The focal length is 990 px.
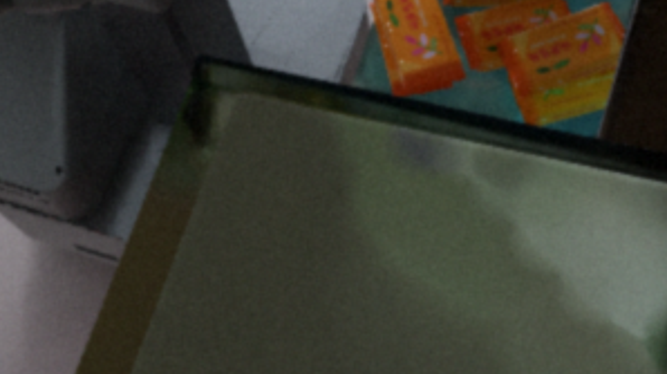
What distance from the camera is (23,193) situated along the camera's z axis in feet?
4.61

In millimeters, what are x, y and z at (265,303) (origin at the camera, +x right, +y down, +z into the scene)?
(-43, 74, 641)

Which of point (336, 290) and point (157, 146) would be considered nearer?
point (336, 290)

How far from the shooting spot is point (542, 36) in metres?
1.02

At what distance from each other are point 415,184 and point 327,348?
121 millimetres

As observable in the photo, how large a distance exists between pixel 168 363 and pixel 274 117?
0.18 metres

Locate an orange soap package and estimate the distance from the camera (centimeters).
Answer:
(406, 21), 104.2 centimeters

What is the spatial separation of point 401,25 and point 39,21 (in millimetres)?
548

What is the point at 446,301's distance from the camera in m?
0.62

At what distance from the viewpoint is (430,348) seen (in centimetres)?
61.5

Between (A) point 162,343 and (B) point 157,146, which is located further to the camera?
(B) point 157,146

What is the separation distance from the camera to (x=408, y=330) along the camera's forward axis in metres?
0.62

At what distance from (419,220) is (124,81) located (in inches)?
34.31

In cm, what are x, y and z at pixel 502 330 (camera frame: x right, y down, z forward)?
(10.3, 8.7, 61.2)

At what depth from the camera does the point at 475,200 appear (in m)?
0.65

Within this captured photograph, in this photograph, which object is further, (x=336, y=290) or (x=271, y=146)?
(x=271, y=146)

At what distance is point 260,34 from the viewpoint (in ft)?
5.05

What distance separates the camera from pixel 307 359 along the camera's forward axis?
24.55 inches
